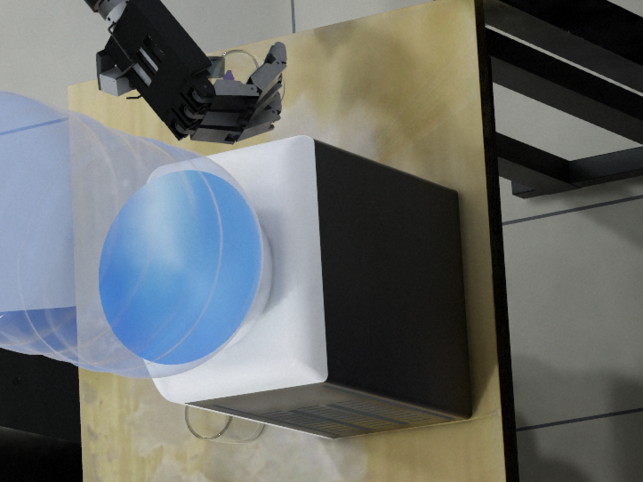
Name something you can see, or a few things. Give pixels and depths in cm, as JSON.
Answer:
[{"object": "blue water bottle", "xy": [12, 211], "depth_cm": 381.1}]

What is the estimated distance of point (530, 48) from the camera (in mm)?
4654

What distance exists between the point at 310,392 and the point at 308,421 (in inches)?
7.53

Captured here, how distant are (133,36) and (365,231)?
372 millimetres

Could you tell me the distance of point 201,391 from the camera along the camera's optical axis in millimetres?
4199

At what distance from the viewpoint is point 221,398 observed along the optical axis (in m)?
4.221

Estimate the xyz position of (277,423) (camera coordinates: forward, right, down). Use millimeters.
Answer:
(4394, -52, 217)

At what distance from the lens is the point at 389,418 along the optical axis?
438.5cm

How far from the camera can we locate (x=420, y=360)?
432.6 centimetres

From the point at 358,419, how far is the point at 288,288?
0.992 feet

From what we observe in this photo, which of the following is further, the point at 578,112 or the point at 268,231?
the point at 578,112

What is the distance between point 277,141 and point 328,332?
0.740ft

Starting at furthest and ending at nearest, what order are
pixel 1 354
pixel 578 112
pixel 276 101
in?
pixel 1 354
pixel 578 112
pixel 276 101

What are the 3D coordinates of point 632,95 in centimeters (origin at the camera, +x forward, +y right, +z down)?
(488.5, 41.1, -19.2)

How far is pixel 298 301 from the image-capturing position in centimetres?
413.7

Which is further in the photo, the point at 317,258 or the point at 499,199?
the point at 499,199

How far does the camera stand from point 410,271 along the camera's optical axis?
14.245ft

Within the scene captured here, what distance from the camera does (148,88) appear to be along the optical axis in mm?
4391
